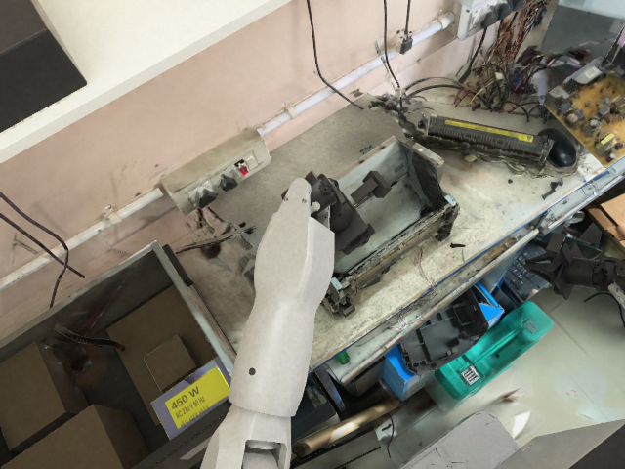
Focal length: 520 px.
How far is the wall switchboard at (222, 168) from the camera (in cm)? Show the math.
Physical size: about 22.7 cm
Opposite edges: (172, 199), (265, 143)
Size in the image = sqrt((265 - 172)^2 + (199 - 143)^2) = 109 px
Distance from the camera = focal length * physical size / size in the image = 520 * 22.7 / 109 = 108.3 cm
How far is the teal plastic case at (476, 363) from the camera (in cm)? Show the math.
Physical size: about 44.3 cm
Opposite edges: (432, 399), (542, 311)
Size in the image = sqrt((542 - 432)^2 + (399 - 311)^2) = 141 px
Distance from the camera = focal length * physical size / size in the image = 520 * 44.3 / 141 = 163.4 cm
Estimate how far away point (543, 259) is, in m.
1.093
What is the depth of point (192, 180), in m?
1.068
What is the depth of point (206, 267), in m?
1.128
